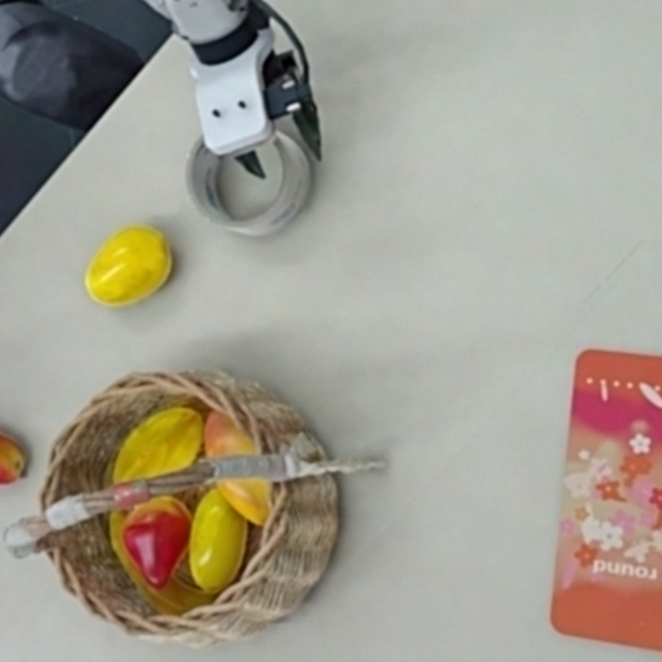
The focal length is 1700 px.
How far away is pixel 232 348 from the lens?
1339 mm

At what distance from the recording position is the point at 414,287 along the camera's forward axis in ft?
4.253

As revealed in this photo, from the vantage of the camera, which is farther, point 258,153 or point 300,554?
point 258,153

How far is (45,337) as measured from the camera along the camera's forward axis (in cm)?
139.0

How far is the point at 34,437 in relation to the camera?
138.8 centimetres

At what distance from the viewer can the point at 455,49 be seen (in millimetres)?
1297

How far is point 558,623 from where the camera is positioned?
1.246m

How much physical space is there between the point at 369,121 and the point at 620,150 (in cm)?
19.6

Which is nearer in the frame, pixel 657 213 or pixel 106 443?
pixel 657 213

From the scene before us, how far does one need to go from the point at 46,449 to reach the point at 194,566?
0.186 meters

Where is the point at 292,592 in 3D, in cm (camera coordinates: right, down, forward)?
(-2.8, 19.1, 126.1)

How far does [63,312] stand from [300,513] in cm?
28.9

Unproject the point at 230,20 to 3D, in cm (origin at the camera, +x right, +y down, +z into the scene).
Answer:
(-7.0, -21.7, 117.5)

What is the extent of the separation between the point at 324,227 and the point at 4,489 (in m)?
0.343

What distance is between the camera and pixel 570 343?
49.49 inches

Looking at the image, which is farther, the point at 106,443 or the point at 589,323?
the point at 106,443

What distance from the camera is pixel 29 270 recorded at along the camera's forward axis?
139.9 centimetres
